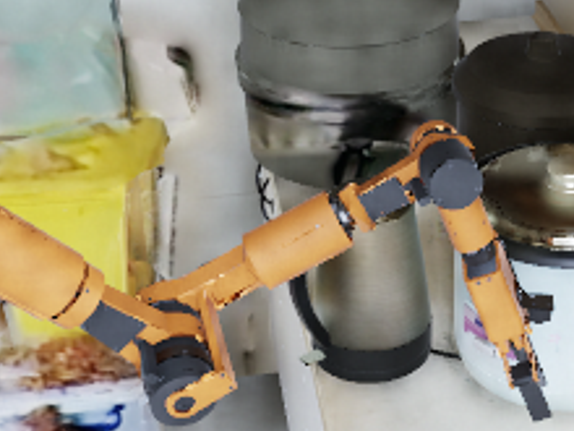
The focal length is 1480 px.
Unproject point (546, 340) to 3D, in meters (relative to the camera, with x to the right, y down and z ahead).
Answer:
(0.310, 0.151, 1.762)

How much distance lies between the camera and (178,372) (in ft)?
4.421

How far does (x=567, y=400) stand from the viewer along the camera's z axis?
1803 millimetres

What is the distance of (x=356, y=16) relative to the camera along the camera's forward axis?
2.215 meters

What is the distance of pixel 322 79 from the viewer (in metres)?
2.235

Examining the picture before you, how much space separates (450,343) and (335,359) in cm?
16.7

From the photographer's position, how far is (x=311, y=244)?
55.46 inches

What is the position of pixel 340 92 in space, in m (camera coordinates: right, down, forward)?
(0.080, -0.185, 2.239)

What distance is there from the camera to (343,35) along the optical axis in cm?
220.3

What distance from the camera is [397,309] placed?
6.130 feet

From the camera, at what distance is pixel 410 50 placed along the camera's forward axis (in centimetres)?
223.1
